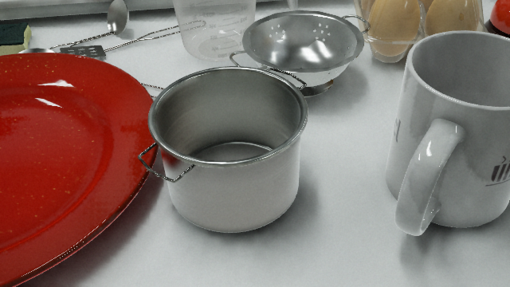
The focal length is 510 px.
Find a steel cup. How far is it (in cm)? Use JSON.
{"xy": [214, 174], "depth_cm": 28.9}
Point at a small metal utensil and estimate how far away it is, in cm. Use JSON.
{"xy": [119, 17], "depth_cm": 52.6}
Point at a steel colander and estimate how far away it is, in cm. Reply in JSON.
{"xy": [303, 53], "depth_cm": 46.5}
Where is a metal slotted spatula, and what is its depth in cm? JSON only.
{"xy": [100, 50], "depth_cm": 49.3}
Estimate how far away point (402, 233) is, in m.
0.322
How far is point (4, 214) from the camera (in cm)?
34.0
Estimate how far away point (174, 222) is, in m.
0.334
